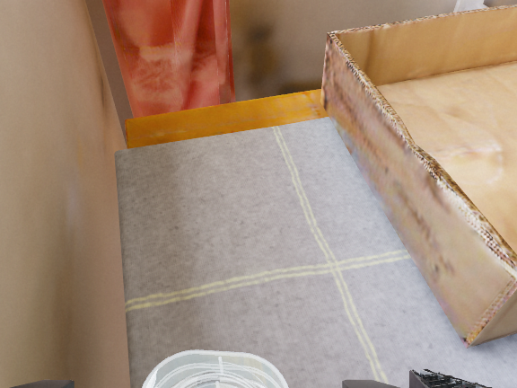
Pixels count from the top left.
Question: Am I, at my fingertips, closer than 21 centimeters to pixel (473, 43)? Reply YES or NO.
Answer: NO

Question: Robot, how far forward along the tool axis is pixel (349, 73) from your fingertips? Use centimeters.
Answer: 18.6

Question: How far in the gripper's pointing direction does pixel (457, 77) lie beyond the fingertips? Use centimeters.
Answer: 26.9

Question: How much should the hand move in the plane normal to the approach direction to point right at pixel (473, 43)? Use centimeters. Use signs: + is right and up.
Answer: (21.9, 19.9)

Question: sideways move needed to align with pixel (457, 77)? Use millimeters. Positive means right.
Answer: 209

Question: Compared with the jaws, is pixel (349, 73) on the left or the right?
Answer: right

